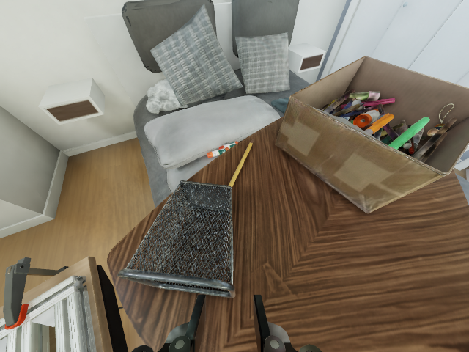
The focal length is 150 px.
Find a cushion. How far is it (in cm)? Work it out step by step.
Position in the image: (208, 76)
Opposite edges: (166, 77), (221, 47)
Size in the image = sqrt((221 - 166)^2 + (77 - 47)^2) = 63 px
Actual size: about 42.6 cm
Depth = focal length * actual size / size in the image = 150 * 42.6 / 63 = 101.4 cm
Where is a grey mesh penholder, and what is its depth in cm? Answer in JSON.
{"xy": [224, 285], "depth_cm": 11.5}
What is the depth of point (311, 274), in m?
0.197
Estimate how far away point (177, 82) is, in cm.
105.6
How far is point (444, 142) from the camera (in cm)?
24.0
